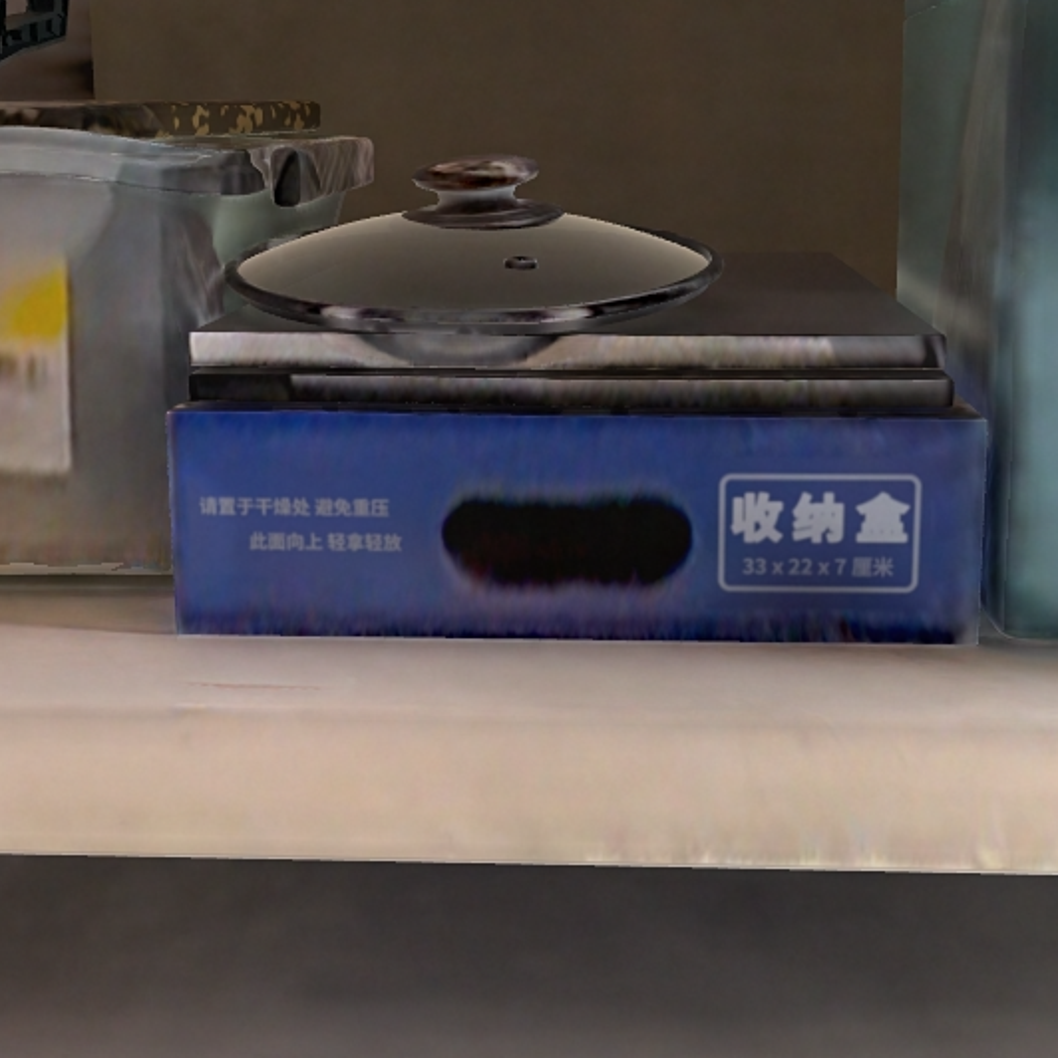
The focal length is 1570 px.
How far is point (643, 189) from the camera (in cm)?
81.3
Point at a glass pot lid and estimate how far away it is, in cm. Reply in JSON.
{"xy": [478, 237], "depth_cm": 46.4}
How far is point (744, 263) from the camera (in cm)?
65.2
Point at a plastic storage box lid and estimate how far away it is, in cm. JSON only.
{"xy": [289, 160], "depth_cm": 49.4}
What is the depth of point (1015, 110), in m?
0.416
